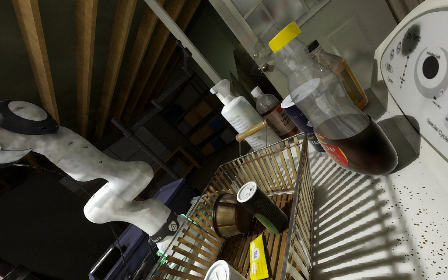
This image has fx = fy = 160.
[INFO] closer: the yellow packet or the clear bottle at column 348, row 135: the clear bottle
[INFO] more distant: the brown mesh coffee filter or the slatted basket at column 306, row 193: the brown mesh coffee filter
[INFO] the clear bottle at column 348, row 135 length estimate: 8.8 inches
